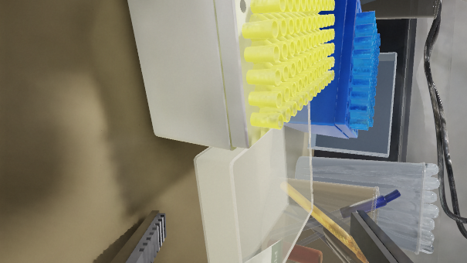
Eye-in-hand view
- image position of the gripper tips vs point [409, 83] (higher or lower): lower
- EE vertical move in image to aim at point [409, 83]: up
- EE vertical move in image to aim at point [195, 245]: down
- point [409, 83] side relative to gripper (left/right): right
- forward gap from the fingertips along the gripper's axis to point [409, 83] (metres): 0.278
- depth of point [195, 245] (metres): 0.189
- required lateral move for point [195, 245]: left
